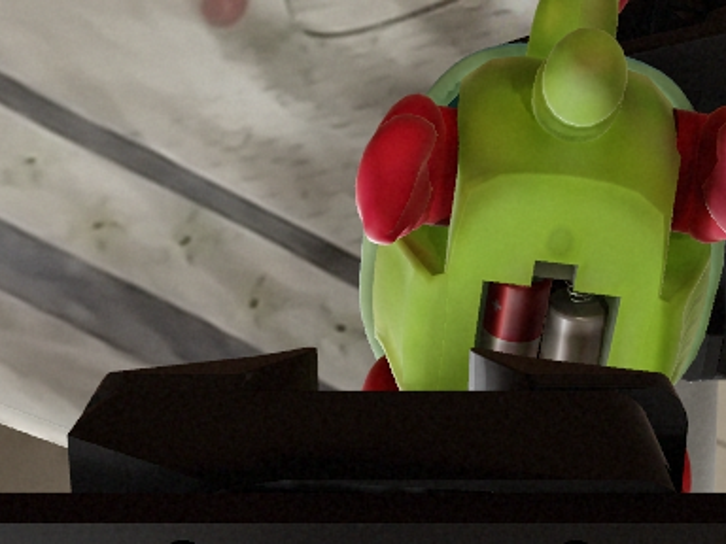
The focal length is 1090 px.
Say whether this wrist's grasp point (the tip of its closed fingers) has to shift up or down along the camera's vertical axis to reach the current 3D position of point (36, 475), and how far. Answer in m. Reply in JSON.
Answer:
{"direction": "down", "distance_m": 0.133}

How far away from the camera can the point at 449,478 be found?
11.9 centimetres

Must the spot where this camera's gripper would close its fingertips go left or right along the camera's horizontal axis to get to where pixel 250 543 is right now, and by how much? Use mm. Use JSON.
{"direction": "left", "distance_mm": 18}

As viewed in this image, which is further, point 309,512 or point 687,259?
point 687,259

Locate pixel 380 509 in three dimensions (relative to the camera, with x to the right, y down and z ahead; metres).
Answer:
(0.002, 0.025, 0.112)

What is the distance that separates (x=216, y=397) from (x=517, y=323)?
122 mm

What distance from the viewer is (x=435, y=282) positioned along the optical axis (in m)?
0.24

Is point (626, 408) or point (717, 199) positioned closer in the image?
point (626, 408)

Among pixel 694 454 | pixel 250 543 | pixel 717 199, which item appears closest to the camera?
pixel 250 543

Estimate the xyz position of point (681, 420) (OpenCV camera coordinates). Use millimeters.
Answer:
(40, 19, 136)

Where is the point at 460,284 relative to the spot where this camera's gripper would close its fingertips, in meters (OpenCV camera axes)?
(0.015, -0.019, 0.022)

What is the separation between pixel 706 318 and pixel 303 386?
13.0cm

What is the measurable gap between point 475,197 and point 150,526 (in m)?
0.13

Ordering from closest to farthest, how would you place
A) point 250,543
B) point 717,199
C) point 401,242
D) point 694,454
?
point 250,543 < point 717,199 < point 401,242 < point 694,454

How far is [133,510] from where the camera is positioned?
11.3 centimetres

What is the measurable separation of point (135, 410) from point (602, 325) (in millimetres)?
139

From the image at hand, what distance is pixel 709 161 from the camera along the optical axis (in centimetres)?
22.9

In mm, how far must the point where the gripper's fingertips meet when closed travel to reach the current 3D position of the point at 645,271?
60

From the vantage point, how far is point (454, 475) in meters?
0.12

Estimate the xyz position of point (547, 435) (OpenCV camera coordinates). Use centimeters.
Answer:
(2.1, 1.9, 12.5)

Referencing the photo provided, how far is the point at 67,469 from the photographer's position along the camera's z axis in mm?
833

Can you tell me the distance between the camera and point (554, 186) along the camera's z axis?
224mm

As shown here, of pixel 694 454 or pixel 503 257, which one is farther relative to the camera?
pixel 694 454

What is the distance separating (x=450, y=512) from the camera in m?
0.11

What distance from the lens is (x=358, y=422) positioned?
0.13 meters

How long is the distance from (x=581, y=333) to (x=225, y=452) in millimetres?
133
